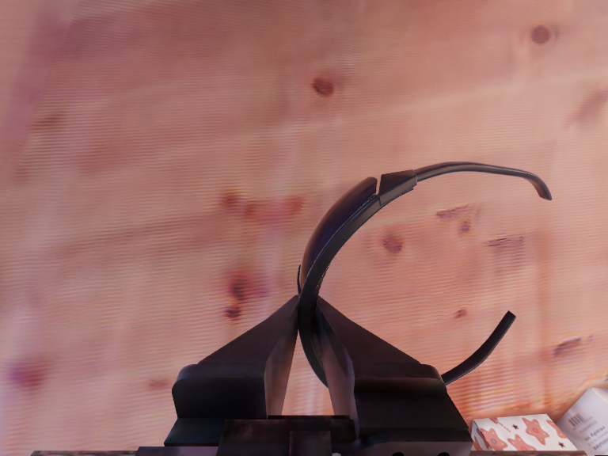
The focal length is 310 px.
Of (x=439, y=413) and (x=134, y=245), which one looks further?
(x=134, y=245)

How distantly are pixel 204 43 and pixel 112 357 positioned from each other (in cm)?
27.7

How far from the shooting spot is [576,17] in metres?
0.217

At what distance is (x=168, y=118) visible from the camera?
0.700ft

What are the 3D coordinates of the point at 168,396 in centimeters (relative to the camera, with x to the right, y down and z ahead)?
(-13.6, 16.9, 31.2)

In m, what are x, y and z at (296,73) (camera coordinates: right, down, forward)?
(-0.005, -0.105, 0.211)

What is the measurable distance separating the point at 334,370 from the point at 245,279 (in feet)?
0.529

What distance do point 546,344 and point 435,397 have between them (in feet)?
1.154

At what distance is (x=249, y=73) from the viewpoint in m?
0.208

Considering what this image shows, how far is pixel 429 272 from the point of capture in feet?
0.946

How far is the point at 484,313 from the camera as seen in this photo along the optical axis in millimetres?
316

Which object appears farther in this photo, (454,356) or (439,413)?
(454,356)

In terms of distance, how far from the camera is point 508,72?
227 mm

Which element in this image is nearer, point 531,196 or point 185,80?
point 185,80

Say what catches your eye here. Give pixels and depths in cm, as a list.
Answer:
- sunglasses [315, 267]: 14.0 cm

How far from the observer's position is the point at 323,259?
13.8 cm

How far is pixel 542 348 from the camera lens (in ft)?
1.134

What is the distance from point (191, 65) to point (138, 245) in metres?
0.141
